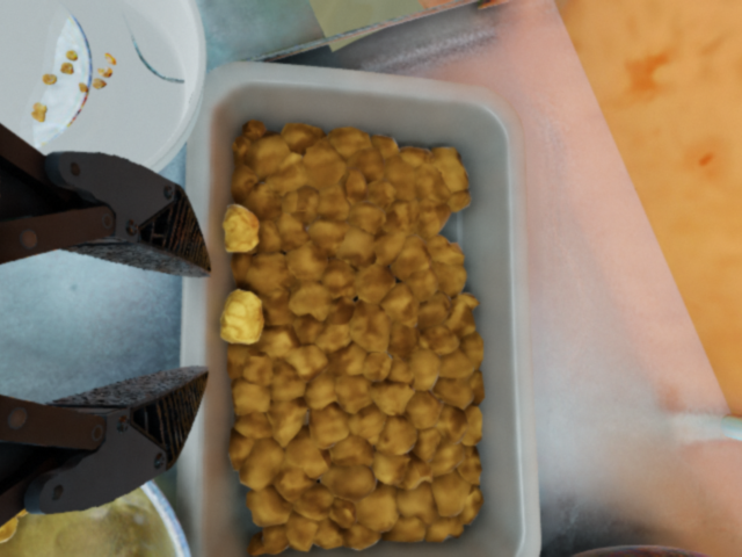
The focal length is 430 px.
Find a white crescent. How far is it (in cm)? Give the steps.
Position in the image: (67, 101)
Opposite edges: (51, 141), (83, 32)
Size in the image = sqrt((83 - 51)**2 + (141 - 32)**2) = 114 px
Physical size ~ 6.5 cm
Depth = focal length * physical size / size in the image = 430 * 6.5 / 114 = 24.5 cm
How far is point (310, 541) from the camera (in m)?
0.255
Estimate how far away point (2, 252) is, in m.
0.084
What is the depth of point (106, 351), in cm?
26.4
